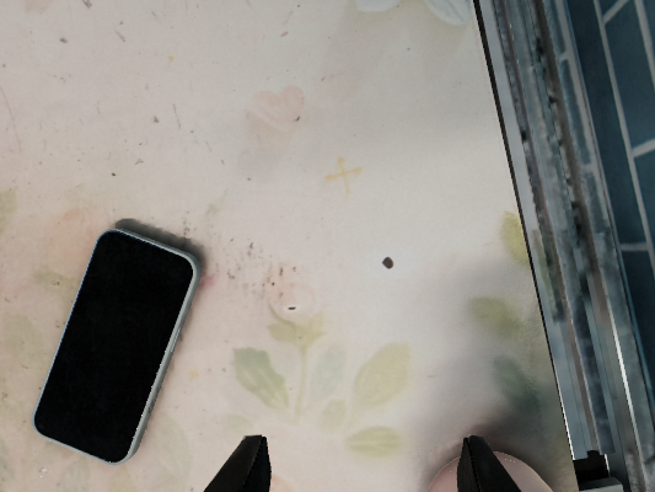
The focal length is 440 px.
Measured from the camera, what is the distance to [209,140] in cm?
31.2

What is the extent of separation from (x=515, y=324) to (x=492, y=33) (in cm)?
20.5

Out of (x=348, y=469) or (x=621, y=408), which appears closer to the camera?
(x=348, y=469)

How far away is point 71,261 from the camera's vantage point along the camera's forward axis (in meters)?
0.318

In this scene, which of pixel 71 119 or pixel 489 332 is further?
pixel 71 119

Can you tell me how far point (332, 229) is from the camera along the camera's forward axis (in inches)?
11.86

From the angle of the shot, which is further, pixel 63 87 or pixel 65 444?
pixel 63 87

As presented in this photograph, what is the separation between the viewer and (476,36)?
29.6cm

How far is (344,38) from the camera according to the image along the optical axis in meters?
0.305

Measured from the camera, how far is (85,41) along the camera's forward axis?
323 mm

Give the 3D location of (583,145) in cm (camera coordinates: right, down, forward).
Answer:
(19.2, -7.5, 31.6)

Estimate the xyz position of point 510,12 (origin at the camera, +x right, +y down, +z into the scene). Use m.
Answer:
(0.131, -0.166, 0.304)

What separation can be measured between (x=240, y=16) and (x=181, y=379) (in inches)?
10.15

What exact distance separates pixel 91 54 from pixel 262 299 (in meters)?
0.214

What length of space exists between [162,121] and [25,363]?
196mm

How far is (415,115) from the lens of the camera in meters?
0.298

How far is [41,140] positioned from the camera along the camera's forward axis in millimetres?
323
